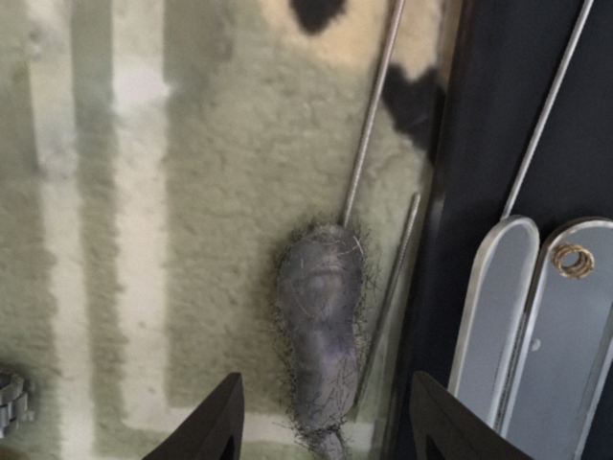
**Question:** At what distance from the camera does pixel [246, 151] appear? Report lengths in m. Roughly is fine. Answer in JSON.
**Answer:** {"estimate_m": 0.13}

**Question:** The long steel needle at [396, 23] — depth? Report lengths in m. Roughly is fine. Answer in JSON.
**Answer:** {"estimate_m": 0.11}

**Question:** how far is the gold ring at [584, 254] from the thin metal rod at [550, 96] in real life
Report lengths in m. Roughly is fine. Answer in JSON.
**Answer:** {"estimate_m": 0.05}

**Question:** The thin metal rod at [550, 96] — depth? Report lengths in m. Roughly is fine. Answer in JSON.
**Answer:** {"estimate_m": 0.11}

